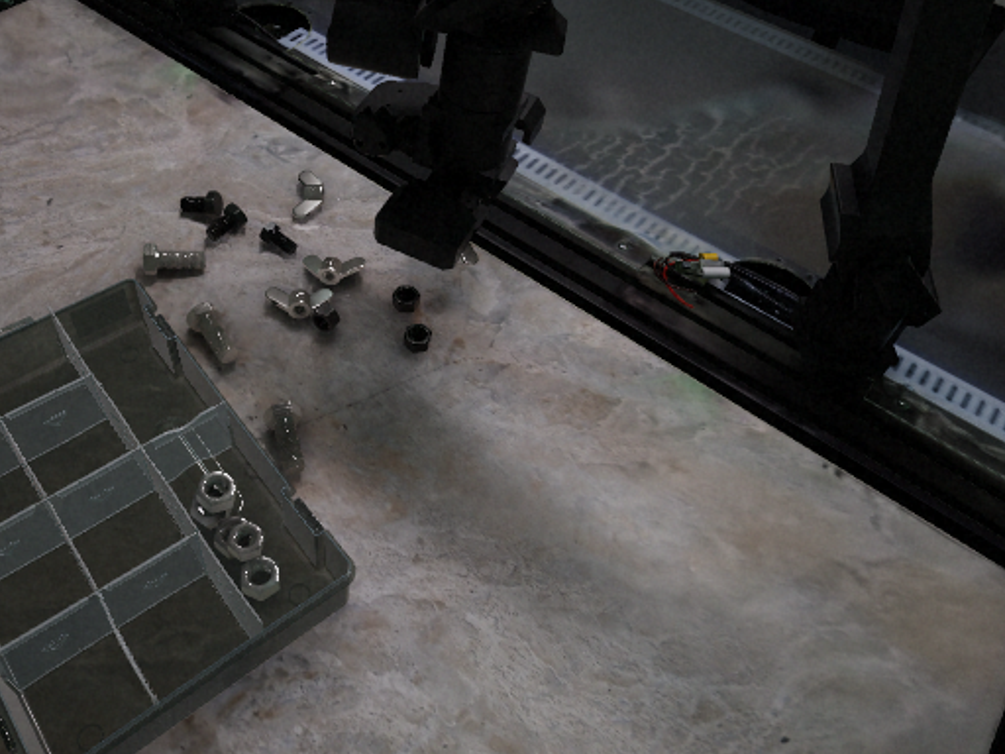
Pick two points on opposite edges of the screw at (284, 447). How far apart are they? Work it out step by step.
Real size: about 5.2 cm
Endpoints: (281, 402), (287, 474)
Size in pixels = sqrt((287 - 281)^2 + (474 - 402)^2) = 72 px
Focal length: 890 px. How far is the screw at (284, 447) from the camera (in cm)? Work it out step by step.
Distance from the camera = focal length * real size / size in pixels = 890 * 5.2 / 72 = 64.3 cm
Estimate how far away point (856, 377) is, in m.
0.720
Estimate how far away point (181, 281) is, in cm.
74.4
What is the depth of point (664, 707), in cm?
54.1
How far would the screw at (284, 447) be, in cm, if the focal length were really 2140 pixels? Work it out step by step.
Distance from the camera = focal length * real size / size in pixels = 2140 * 5.2 / 72 = 154.6 cm
